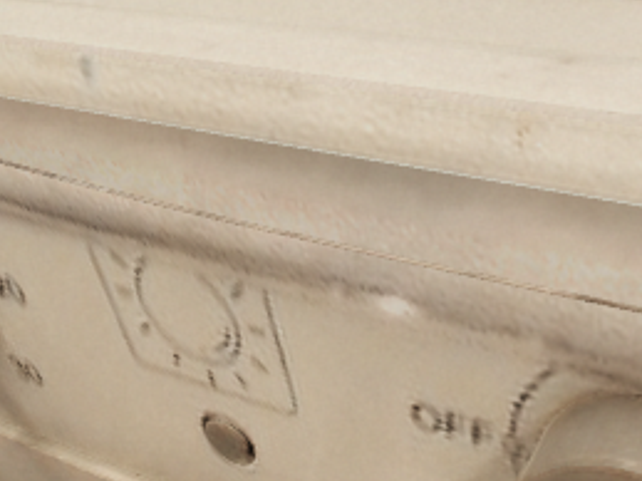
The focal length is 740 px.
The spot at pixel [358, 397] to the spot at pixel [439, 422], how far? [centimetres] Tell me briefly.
I get 1.6 cm.
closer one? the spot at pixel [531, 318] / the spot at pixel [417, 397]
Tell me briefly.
The spot at pixel [531, 318] is closer to the camera.
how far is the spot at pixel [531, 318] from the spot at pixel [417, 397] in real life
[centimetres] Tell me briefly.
Looks like 3.2 cm.
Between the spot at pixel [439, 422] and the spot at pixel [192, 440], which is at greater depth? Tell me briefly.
I think the spot at pixel [192, 440].
